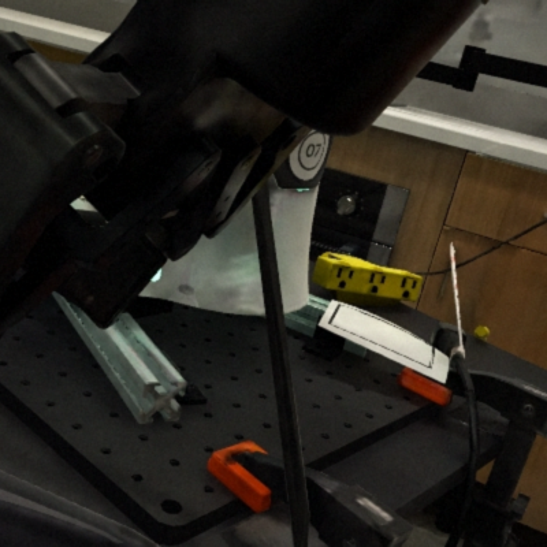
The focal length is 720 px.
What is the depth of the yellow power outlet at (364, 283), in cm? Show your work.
Actual size ≈ 11.1 cm
Opposite edges: (314, 271), (417, 297)
Apparent size = sqrt((417 - 314)^2 + (297 - 271)^2) = 106 px
Distance = focal length * actual size / apparent size = 720 * 11.1 / 106 = 75.4 cm
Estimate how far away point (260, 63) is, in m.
0.144
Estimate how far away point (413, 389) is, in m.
0.514
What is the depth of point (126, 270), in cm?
25.0
